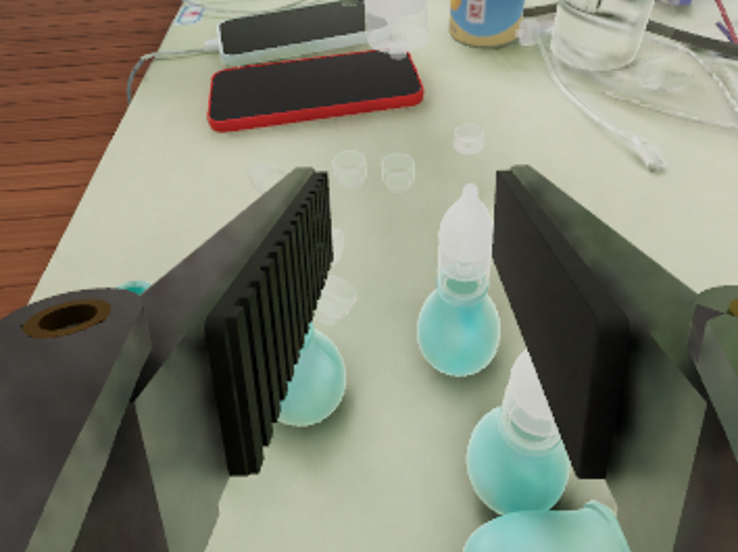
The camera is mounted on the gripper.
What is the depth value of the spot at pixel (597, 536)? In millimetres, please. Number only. 169
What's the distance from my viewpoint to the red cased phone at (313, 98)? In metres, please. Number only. 0.365
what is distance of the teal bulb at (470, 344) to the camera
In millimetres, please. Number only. 211
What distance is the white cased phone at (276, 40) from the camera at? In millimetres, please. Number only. 423
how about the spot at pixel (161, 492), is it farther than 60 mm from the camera no
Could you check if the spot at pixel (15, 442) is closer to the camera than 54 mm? yes
